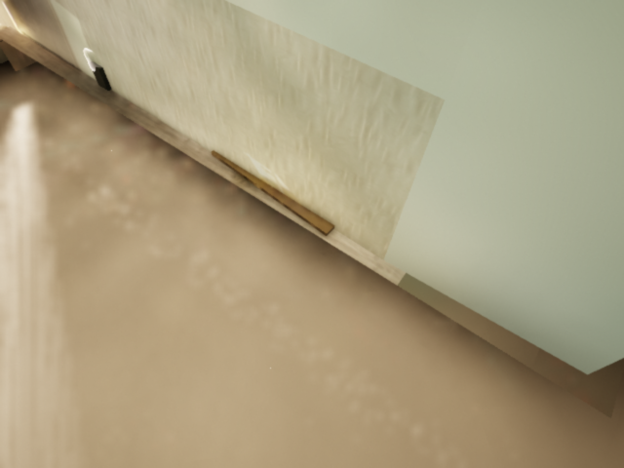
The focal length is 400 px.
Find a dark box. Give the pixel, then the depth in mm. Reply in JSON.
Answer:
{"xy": [101, 77], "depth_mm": 2058}

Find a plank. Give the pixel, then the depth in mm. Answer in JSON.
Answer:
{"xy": [319, 223], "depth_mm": 1662}

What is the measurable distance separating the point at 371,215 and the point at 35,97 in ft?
8.010

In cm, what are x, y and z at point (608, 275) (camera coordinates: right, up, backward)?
(79.1, -11.0, -106.2)

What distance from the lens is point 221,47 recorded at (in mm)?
1366

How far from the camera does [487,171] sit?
3.463 ft

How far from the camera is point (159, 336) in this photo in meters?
1.724

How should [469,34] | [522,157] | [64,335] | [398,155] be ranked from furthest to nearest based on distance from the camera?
[64,335]
[398,155]
[522,157]
[469,34]

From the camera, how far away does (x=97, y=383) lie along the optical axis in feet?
5.252

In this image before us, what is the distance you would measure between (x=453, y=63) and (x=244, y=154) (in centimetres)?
102.9

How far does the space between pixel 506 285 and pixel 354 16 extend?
941 mm

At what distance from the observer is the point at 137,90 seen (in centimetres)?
195.0

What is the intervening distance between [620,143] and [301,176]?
3.325ft

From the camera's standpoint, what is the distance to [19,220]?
203.0 cm

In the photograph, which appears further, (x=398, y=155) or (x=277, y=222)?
(x=277, y=222)

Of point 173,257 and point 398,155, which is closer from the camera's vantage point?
point 398,155

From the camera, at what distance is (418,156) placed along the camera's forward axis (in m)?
1.152

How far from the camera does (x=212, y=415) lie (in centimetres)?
155.5

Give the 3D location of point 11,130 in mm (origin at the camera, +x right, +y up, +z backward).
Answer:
(-1812, 626, -2403)
